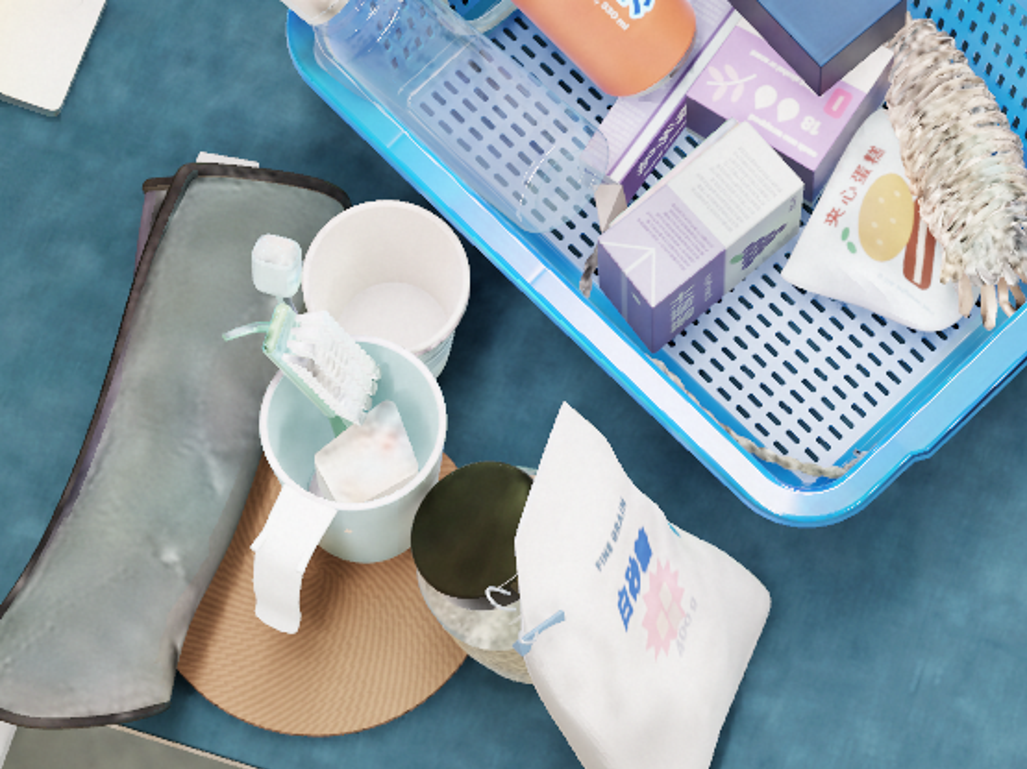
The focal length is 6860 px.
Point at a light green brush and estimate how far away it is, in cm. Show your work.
Pixel: (328, 361)
Opposite edges: (297, 386), (349, 334)
Span in the image = √((349 − 297)² + (386 − 334)²) = 74 px
True span ≈ 3.1 cm
Distance = focal length × true span ÷ span in the image = 6860 × 3.1 ÷ 74 = 287.4 cm
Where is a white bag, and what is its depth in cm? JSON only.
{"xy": [654, 592], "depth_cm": 296.6}
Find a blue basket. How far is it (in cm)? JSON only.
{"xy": [920, 409], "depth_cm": 298.0}
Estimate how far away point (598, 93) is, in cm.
312.8
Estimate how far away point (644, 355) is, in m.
2.984
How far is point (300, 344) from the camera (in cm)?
292.1
